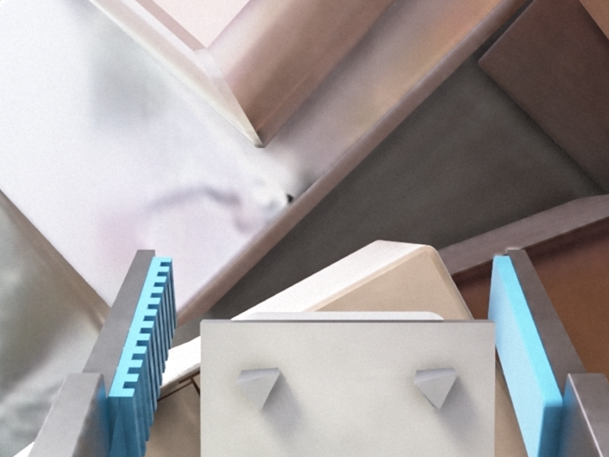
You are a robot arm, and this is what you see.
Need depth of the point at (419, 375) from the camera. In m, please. 0.085
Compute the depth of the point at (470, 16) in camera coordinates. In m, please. 0.333
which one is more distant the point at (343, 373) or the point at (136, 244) point at (136, 244)
